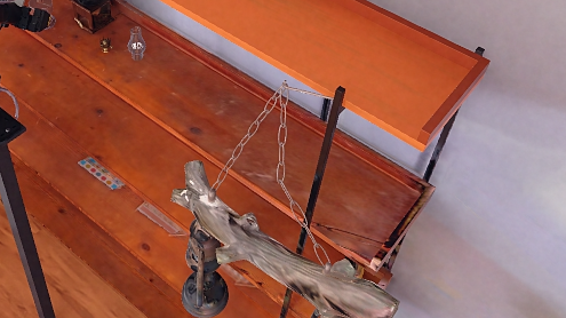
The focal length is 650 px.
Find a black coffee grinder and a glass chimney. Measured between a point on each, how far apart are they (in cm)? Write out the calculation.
Black coffee grinder: at (93, 8), depth ≈ 188.4 cm
Glass chimney: at (134, 45), depth ≈ 180.6 cm
Offset across the image ≈ 17.0 cm
Depth offset = 188.4 - 180.6 = 7.8 cm
Distance = √(offset across the image² + depth offset²) = √(17.0² + 7.8²) = 18.7 cm
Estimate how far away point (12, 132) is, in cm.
162.3
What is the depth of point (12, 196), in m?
1.883
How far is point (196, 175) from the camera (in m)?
1.591
